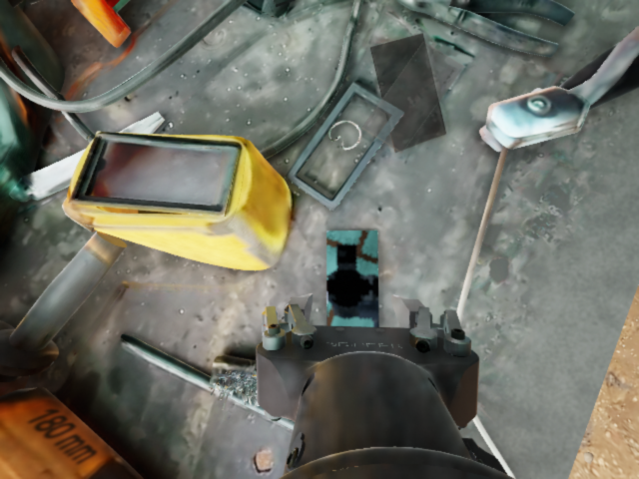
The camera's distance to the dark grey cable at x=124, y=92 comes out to 25.5 centimeters.
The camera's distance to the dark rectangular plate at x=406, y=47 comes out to 27.9 centimeters.
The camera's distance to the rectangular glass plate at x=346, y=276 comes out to 27.2 centimeters.
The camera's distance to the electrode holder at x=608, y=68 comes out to 20.9 centimeters.
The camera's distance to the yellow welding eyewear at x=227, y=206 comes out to 20.1 centimeters.
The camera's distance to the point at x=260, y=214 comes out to 22.9 centimeters.
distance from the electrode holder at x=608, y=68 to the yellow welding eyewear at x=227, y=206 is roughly 31.1 centimeters
